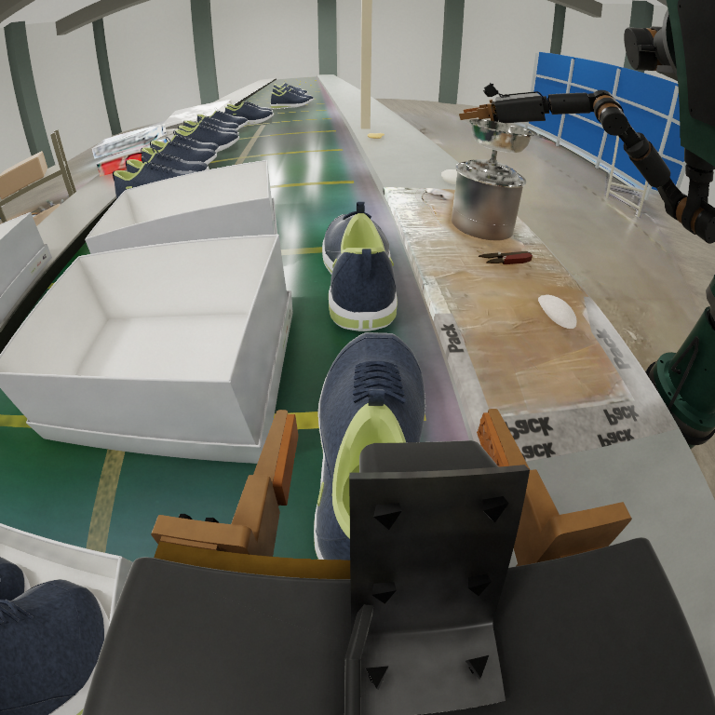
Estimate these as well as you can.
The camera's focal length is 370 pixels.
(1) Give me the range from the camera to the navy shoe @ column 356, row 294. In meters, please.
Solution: Somewhere near 0.420 m.
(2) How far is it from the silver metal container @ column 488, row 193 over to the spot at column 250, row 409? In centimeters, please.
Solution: Around 49.3 cm.
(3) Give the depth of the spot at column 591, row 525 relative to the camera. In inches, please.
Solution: Its depth is about 3.0 in.
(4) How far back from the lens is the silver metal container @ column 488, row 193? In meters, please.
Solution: I'd estimate 0.533 m.
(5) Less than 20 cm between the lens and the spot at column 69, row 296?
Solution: no
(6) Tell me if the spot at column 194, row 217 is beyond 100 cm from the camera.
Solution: no
